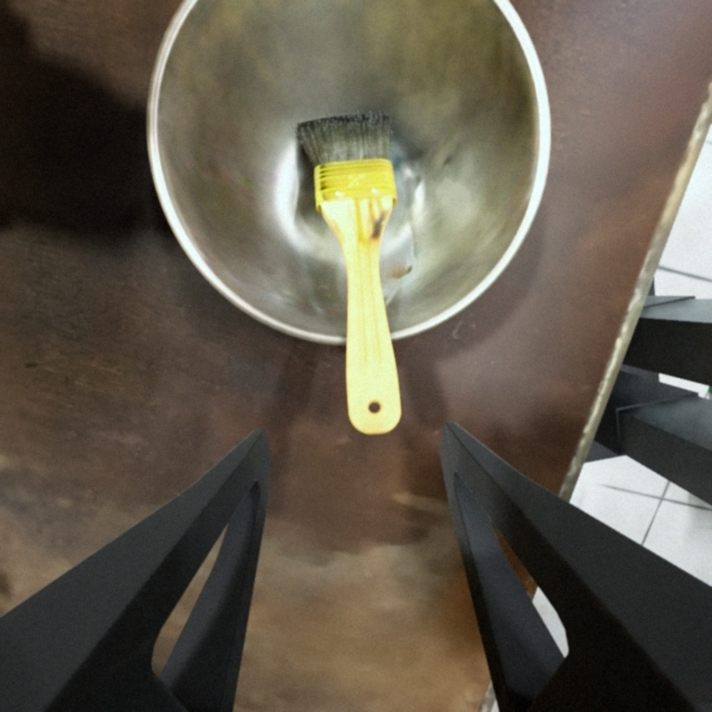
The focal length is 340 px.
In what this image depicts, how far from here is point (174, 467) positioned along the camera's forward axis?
256mm

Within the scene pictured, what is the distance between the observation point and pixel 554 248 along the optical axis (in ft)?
0.757

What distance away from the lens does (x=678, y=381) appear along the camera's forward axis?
37.69 inches

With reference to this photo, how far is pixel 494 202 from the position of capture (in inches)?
7.04

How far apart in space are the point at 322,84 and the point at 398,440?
23.0cm

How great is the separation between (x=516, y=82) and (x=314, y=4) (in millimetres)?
102

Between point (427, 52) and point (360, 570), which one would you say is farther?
point (360, 570)

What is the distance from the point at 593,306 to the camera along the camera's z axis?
0.779 ft

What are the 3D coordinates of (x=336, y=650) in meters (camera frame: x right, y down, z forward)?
(-0.016, 0.243, 0.285)

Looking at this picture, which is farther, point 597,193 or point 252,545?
point 597,193

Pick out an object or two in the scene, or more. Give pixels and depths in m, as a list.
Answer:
- yellow paint brush [367, 195]: 0.183 m

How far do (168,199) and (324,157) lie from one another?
0.089m

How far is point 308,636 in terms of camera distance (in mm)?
282

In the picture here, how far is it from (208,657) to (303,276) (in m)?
0.182

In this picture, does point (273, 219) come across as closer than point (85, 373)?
Yes

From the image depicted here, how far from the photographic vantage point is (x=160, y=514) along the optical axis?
2.49 inches

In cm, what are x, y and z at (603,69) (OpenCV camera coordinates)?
(15.2, -17.7, 21.2)

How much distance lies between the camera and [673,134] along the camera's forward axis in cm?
21.9
